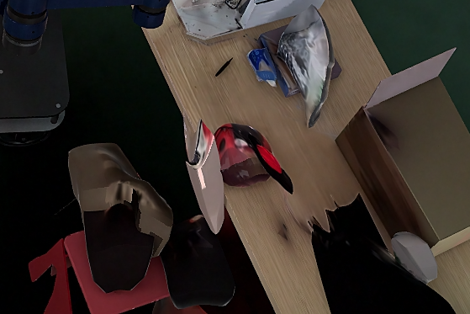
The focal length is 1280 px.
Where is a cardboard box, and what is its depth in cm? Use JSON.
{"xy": [420, 186], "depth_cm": 315.8}
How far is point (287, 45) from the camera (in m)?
3.392
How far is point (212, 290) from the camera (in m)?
3.197
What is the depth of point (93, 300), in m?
3.276
